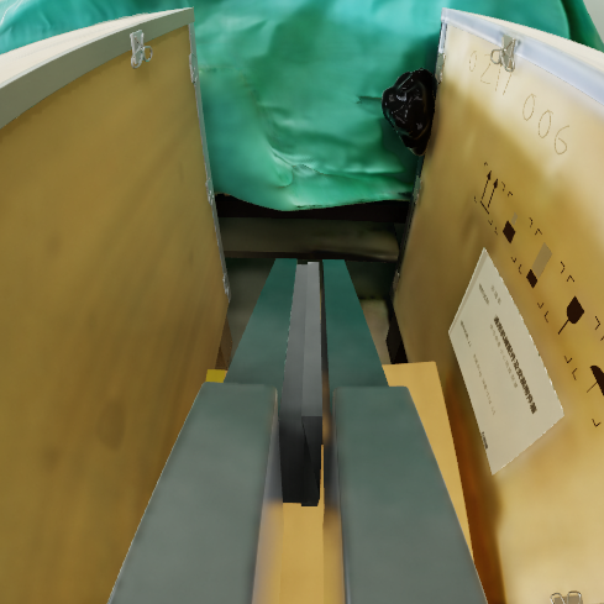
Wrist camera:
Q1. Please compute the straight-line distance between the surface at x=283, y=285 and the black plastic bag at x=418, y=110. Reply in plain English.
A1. 52.0 cm or so.

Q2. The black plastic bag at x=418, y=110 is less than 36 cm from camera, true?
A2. no

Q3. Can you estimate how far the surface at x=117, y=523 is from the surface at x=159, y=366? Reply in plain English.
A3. approx 19.4 cm

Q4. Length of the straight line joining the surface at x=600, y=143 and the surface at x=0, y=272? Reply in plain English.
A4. They're about 40.1 cm apart.

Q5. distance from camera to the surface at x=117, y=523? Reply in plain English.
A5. That's 30.2 cm.

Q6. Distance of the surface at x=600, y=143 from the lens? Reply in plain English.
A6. About 19.8 cm.

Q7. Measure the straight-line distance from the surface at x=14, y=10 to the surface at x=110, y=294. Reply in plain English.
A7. I get 64.2 cm.

